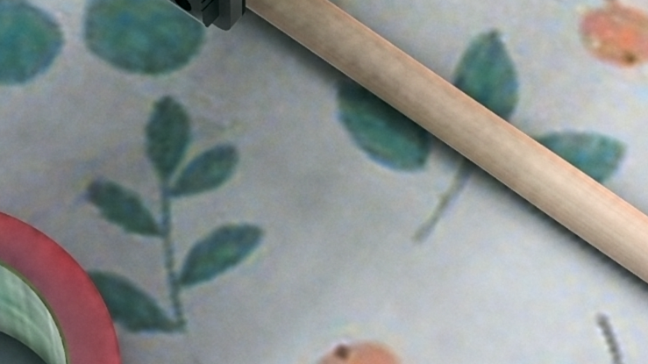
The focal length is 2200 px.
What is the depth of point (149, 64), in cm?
64.1
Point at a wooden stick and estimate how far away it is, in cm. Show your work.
Pixel: (394, 74)
Opposite edges: (508, 186), (537, 142)
Span in pixels = √((537 - 508)² + (186 - 142)²) = 53 px
True span ≈ 1.5 cm
Distance from the camera = focal length · true span / span in pixels = 2200 · 1.5 / 53 = 62.3 cm
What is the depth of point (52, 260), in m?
0.557
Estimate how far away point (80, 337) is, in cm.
54.7
